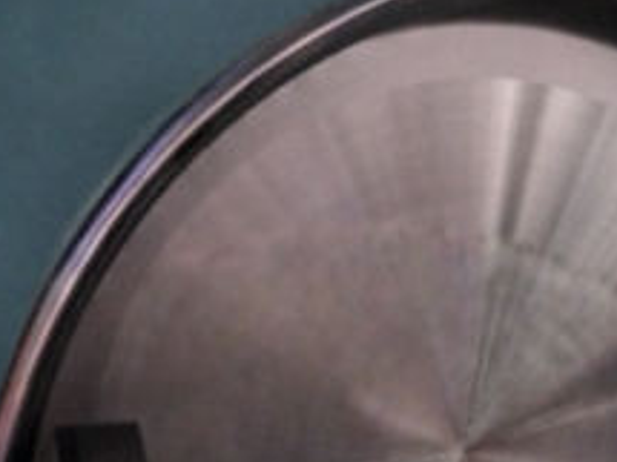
- If you stretched a string from point (x=248, y=365) straight to point (x=357, y=340), how long would it be?
- 1.0cm
- Need depth of point (x=357, y=340) from the camera.
(a) 17.8cm
(b) 53.5cm
(c) 37.1cm
(d) 25.7cm
- a
- How far does the camera sit from point (x=93, y=276)?
(a) 5.0cm
(b) 23.2cm
(c) 13.9cm
(d) 8.3cm
- c
- Now find how far point (x=595, y=219) is from point (x=517, y=78).
(a) 2.9cm
(b) 1.5cm
- b
- What's the depth of point (x=265, y=328) in this frame?
(a) 60.2cm
(b) 9.5cm
(c) 32.5cm
(d) 17.5cm
- d
- what is distance between point (x=486, y=265) and point (x=265, y=328)
(a) 3.7cm
(b) 2.1cm
- b
